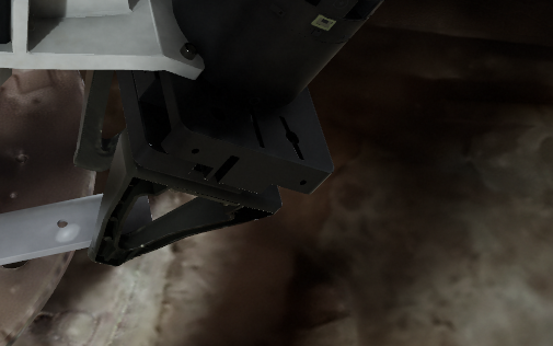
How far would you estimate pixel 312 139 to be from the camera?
39.8 cm

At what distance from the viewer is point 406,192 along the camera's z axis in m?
0.663

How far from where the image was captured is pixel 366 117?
27.46 inches

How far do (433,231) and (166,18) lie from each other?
0.305 metres

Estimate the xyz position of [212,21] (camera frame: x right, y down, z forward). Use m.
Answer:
(-0.021, -0.049, 0.372)

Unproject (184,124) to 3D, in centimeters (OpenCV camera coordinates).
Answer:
(-2.9, -1.5, 35.8)

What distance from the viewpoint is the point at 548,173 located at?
2.195ft

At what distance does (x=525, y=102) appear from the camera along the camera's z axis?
0.703 meters

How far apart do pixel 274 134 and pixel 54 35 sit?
7.9cm

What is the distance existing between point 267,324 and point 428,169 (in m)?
0.140

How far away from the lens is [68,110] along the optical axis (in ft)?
1.970

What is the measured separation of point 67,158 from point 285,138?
222mm

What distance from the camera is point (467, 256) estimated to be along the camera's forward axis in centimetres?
63.5

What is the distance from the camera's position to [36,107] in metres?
0.602

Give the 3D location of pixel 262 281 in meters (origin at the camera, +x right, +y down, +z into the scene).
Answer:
(-0.008, 0.060, 0.627)

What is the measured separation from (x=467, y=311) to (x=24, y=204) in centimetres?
23.9

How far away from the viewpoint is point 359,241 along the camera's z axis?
64.2 cm
